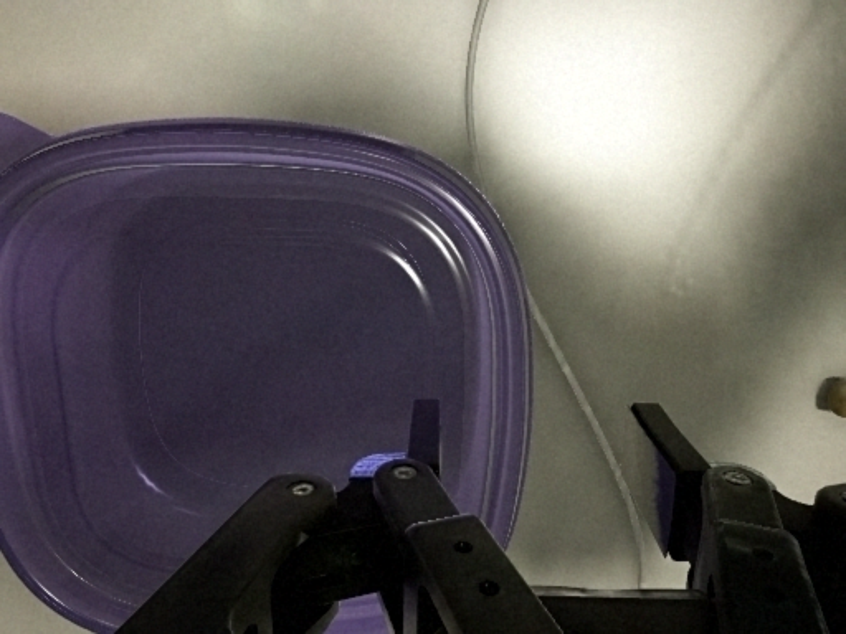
> Tell me which is closer to the gripper: the spot at (587,393) or the spot at (764,423).
the spot at (587,393)
> Does the end effector have to travel left to line up with the spot at (711,360)? Yes or no?
no
> how far ahead of the gripper tips is the spot at (711,360) along its axis
In inches, please. Roughly is fine. Spell it out.
three inches
